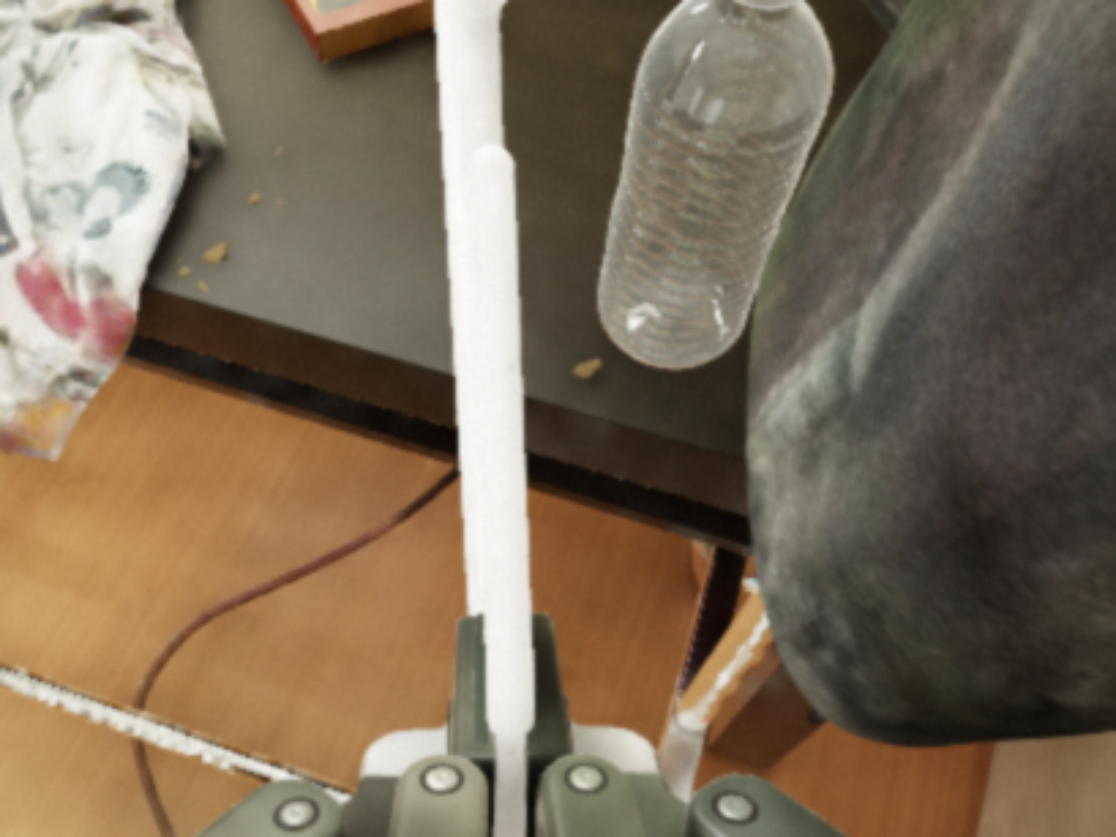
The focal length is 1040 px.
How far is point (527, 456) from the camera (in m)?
0.713
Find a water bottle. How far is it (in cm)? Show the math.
Position in the image: (697, 224)
Edge pixels: (625, 149), (796, 184)
Size in the image = sqrt((796 - 625)^2 + (184 - 149)^2) = 175 px
Physical size ≈ 6.4 cm
Depth = focal length * physical size / size in the image = 1040 * 6.4 / 175 = 38.0 cm
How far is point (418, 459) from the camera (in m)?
0.966
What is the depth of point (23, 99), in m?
0.502
